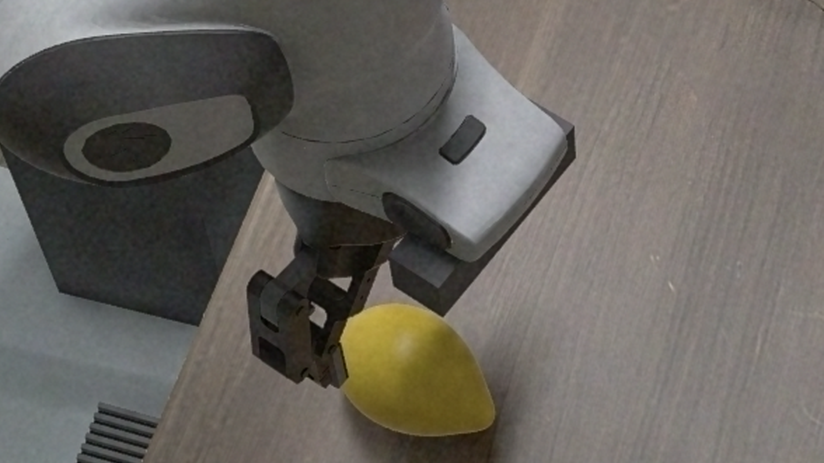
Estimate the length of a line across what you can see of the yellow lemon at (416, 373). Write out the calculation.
True size ≈ 6.3 cm
Endpoints: (412, 305), (420, 436)
Size in pixels = √((420 - 412)² + (436 - 305)²) = 131 px
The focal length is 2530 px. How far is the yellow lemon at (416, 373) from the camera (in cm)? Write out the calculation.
Depth = focal length · true size / size in pixels = 2530 · 6.3 / 131 = 121.7 cm
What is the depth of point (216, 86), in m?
0.895
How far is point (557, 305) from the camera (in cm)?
127.7
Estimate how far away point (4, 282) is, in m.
1.892
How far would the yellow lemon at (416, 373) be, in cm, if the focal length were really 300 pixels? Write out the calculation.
Depth = focal length · true size / size in pixels = 300 · 6.3 / 131 = 14.4 cm
